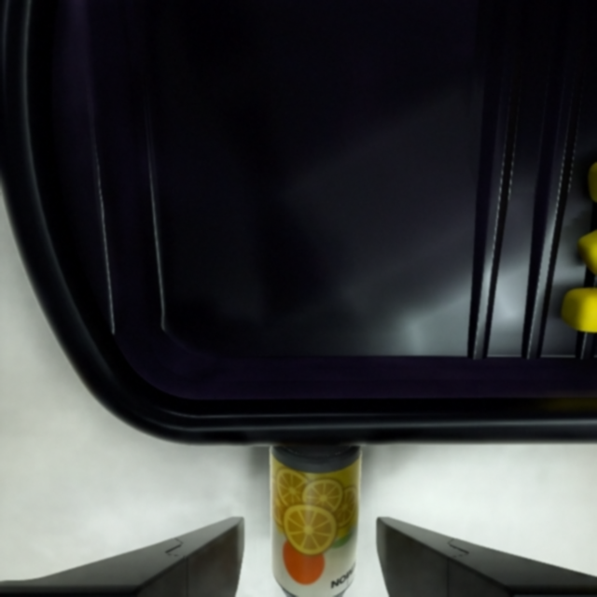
From the camera, how far is the point at [437, 28]? -> 4.5 inches
What's the distance from my viewpoint to the point at [536, 284]? -> 5.0 inches
I need the depth offset of the point at [56, 496] relative to the point at [477, 424], please. -> 1.6 inches
